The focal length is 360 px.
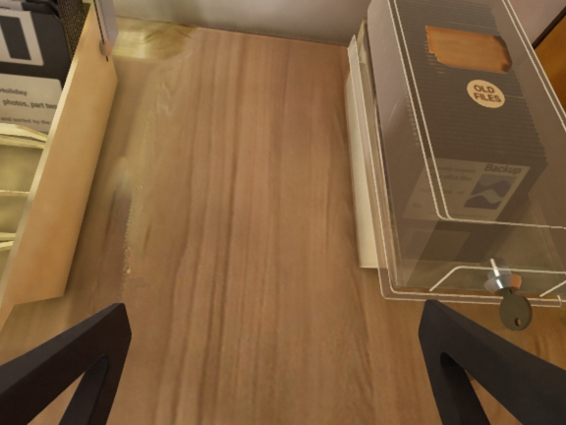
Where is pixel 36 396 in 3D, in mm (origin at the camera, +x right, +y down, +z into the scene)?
(-48, 36, 71)

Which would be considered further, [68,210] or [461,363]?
[68,210]

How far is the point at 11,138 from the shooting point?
0.248 metres

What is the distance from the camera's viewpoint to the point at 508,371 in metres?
0.070

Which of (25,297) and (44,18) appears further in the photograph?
(44,18)

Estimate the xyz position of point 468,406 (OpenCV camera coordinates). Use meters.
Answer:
(0.046, 0.048, 0.091)

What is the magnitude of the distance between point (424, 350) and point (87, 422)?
9.3 cm

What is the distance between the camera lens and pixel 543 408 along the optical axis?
0.203 ft

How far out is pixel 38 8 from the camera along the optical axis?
0.230 metres

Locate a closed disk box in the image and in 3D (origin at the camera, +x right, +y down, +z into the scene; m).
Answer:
(462, 200), at (0.094, -0.006, 0.192)

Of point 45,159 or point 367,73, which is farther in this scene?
point 367,73

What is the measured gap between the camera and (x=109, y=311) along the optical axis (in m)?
0.100

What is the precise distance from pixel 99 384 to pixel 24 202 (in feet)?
0.745

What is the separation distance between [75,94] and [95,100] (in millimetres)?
37

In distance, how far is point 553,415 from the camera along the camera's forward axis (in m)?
0.060

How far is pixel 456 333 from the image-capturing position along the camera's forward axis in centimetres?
8.9

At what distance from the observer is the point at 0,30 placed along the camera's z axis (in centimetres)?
23.4

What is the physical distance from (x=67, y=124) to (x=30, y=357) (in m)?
0.206
